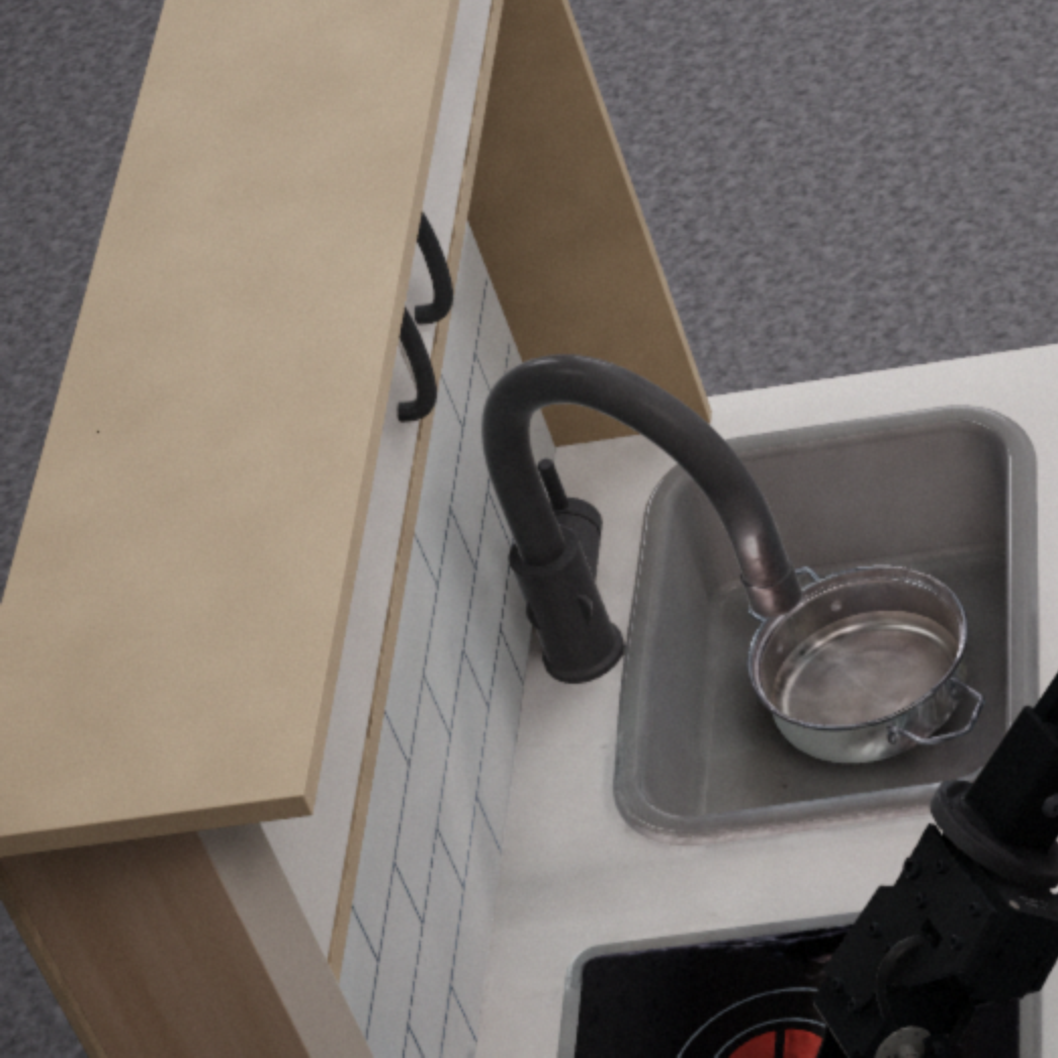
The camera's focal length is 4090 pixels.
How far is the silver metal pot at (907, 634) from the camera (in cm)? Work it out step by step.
Physical span ≈ 10.0 cm
Opposite edges: (750, 682), (968, 636)
Span in the image = sqrt((968 - 750)^2 + (682 - 636)^2) = 223 px
Depth = focal length * physical span / span in the image = 4090 * 10.0 / 223 = 183.4 cm
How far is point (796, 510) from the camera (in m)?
1.89
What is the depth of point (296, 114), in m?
1.42
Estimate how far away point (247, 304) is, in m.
1.34
